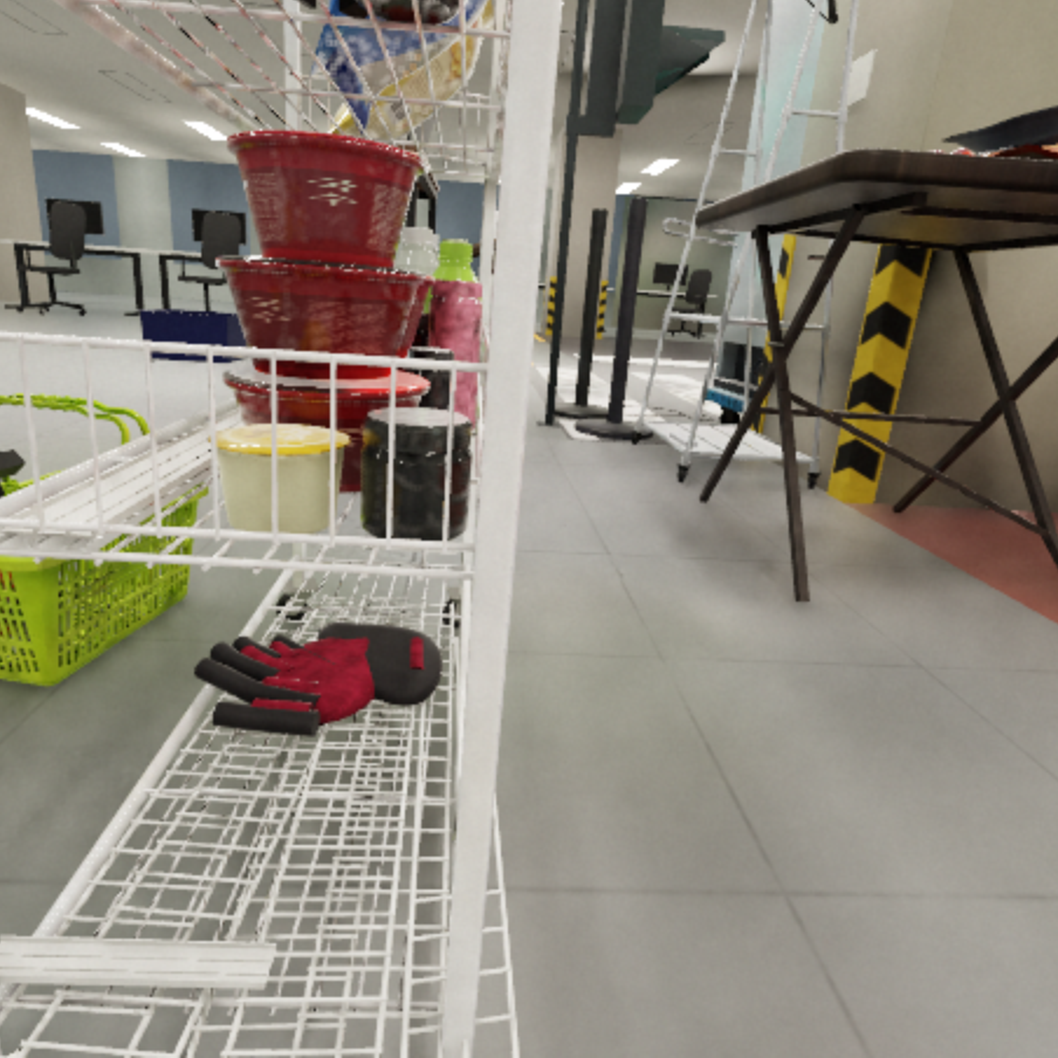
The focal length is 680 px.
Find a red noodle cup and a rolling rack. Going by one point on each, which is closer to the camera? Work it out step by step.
Red noodle cup: at (289, 193), depth ≈ 37.8 cm
Rolling rack: at (717, 443), depth ≈ 217.4 cm
Comparison: 37.8 < 217.4
Answer: red noodle cup
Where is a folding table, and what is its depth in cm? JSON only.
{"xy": [970, 207], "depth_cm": 111.2}
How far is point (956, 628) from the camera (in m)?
1.165
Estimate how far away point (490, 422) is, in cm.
26.1
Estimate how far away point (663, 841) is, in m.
0.659
